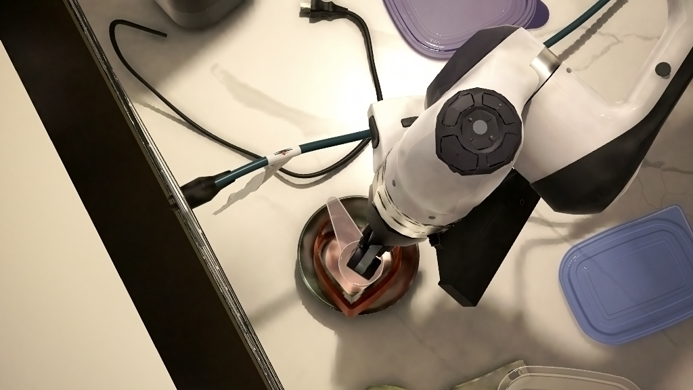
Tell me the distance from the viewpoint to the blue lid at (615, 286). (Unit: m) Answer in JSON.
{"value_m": 1.29}
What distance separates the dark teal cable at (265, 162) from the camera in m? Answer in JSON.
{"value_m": 1.11}
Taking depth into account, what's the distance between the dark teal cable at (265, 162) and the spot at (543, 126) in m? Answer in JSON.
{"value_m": 0.27}
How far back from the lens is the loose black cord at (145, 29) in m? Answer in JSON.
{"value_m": 1.36}
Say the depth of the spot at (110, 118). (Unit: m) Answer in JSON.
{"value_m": 2.33}
